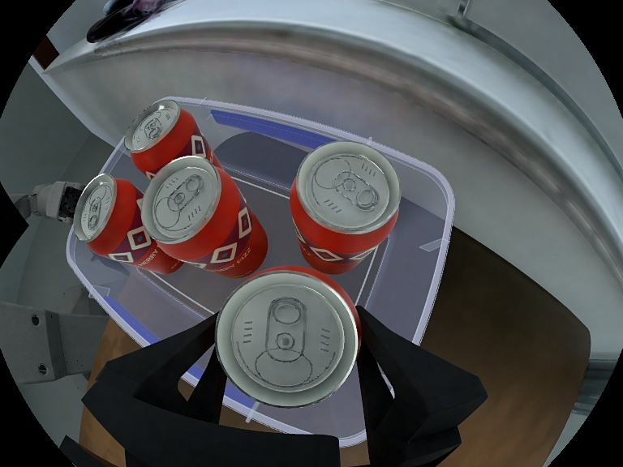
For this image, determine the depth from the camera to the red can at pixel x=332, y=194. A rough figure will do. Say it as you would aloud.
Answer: Eleven centimetres
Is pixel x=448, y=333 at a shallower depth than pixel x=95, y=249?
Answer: No
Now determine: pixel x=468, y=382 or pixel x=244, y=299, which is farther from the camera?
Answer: Pixel x=244, y=299
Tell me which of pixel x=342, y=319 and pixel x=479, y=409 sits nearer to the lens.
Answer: Pixel x=342, y=319
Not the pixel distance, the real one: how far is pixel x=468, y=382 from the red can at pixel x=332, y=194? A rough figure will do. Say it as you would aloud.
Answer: Ten centimetres
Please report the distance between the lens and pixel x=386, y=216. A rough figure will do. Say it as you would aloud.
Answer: Eleven centimetres
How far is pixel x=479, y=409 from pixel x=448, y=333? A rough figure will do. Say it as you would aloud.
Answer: Thirteen centimetres
